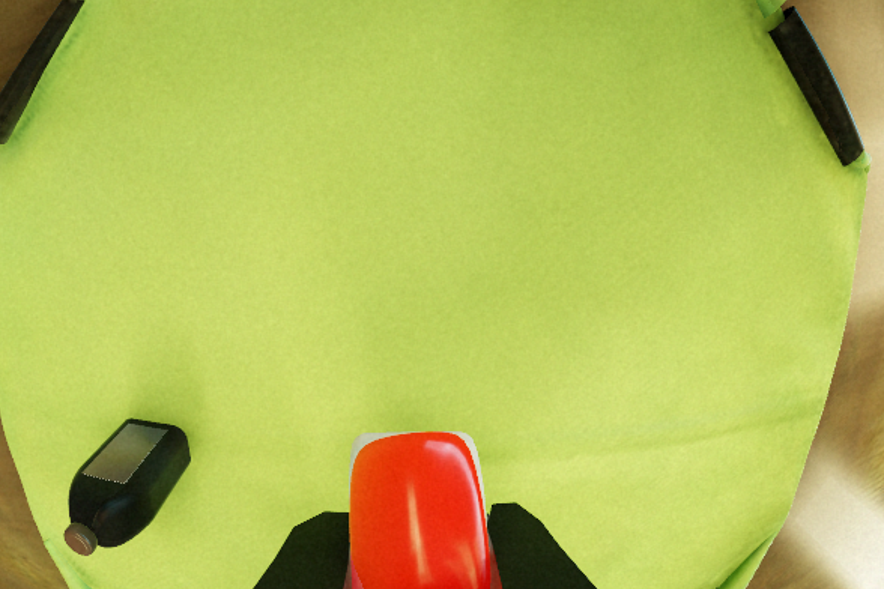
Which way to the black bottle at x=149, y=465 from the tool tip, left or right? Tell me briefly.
Left, judging by the image.
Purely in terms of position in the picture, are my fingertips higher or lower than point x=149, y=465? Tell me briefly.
In the picture, the fingertips appear lower than point x=149, y=465.
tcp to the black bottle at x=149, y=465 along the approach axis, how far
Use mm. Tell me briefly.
Around 12 mm to go.
